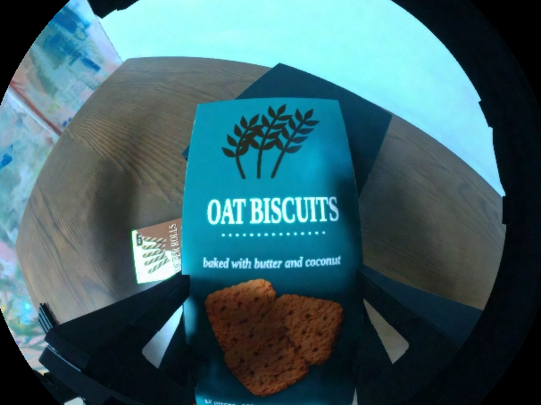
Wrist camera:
(1) From where this photo was taken, how far away is the teal cookie box at [282, 356]? Answer in centimeters. Number only.
Solution: 6.4
(2) Could you estimate how far the spot at pixel [265, 138] is from the camera? Answer in centimeters. Number only.
Solution: 8.8
(3) If I'm looking through this camera, how far away is the spot at pixel [96, 161]? Answer in centimeters. Number only.
Solution: 30.5
(4) I want to know how far the spot at pixel [264, 271] is from the camera. Answer in centimeters. Number only.
Solution: 7.4
(5) Give the depth of the spot at pixel [231, 150] relative to the camera. Answer in centimeters. Number only.
Solution: 8.7
(6) please estimate depth for the spot at pixel [194, 113]
Answer in centimeters. Number only.
Solution: 32.5
(7) The spot at pixel [379, 52] is less than 12 cm from camera, true?
Solution: No.
(8) i need the depth for the spot at pixel [392, 197]
Answer in centimeters. Number only.
Solution: 26.4
